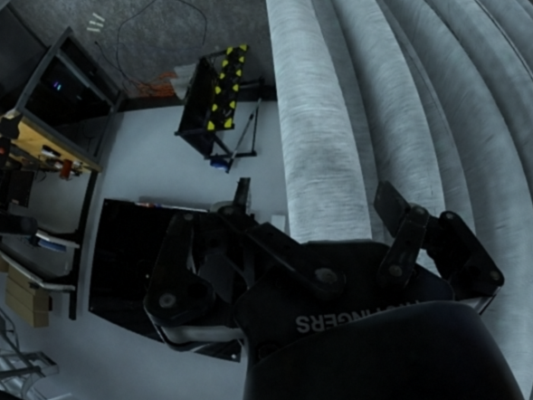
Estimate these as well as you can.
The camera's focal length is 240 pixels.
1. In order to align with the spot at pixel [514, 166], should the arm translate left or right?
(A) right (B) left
A
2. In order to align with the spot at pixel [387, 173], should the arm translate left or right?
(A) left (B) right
B
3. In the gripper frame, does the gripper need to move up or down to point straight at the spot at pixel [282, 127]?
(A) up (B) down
A
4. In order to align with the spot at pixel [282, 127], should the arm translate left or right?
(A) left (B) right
A
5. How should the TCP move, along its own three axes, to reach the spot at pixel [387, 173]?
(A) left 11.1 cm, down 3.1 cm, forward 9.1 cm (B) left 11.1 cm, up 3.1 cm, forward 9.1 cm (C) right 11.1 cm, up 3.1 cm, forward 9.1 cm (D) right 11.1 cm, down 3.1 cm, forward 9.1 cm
D
